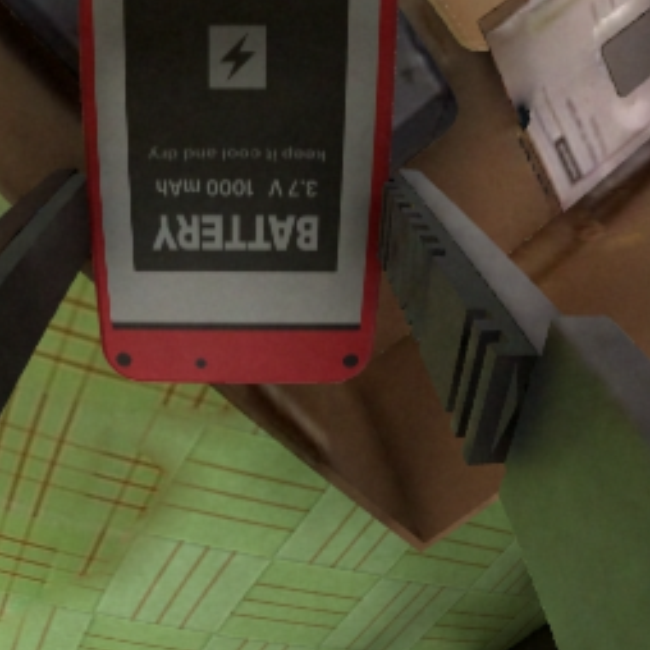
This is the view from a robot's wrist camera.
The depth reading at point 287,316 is 9.8 centimeters.
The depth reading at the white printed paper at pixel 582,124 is 18.5 centimeters.
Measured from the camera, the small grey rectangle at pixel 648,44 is 17.4 centimeters away.
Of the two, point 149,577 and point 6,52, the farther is point 149,577.
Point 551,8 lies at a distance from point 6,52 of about 15.0 centimeters.
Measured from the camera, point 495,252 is 6.8 centimeters away.
